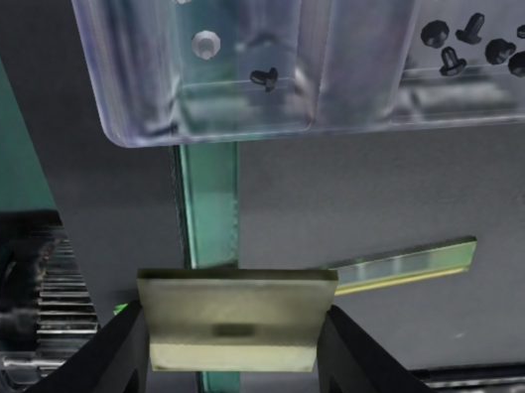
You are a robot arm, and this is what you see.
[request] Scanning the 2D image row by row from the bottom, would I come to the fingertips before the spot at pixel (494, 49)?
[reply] Yes.
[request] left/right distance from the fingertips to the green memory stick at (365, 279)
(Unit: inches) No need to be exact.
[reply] About 2 inches right, I think.
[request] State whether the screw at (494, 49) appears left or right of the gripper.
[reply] The screw at (494, 49)? right.
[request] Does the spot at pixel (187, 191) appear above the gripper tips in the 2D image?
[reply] Yes.
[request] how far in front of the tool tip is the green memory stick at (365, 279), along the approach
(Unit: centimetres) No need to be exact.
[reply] 6 centimetres forward.
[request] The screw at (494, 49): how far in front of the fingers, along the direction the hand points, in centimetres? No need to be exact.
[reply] Still 3 centimetres.
